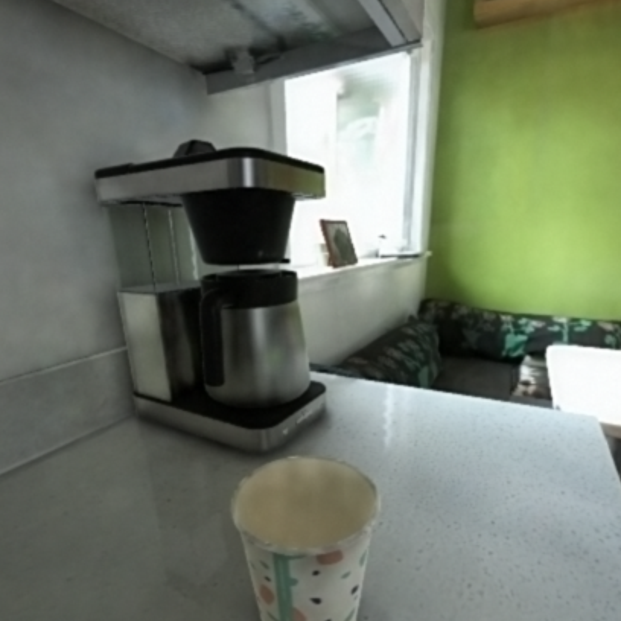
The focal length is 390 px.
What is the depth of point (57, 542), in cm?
35.0
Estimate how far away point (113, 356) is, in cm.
56.2
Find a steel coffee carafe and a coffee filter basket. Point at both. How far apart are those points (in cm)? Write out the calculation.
Steel coffee carafe: pixel (259, 363), depth ≈ 49.5 cm
Coffee filter basket: pixel (251, 219), depth ≈ 44.0 cm
Difference across the image ≈ 16.2 cm
Depth difference = 49.5 − 44.0 = 5.5 cm
Distance = √(difference across the image² + depth difference²) = √(16.2² + 5.5²) = 17.1 cm
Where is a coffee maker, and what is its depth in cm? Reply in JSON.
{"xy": [156, 280], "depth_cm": 49.5}
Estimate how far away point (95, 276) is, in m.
0.54
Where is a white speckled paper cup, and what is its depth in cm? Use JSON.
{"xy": [308, 545], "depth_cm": 28.7}
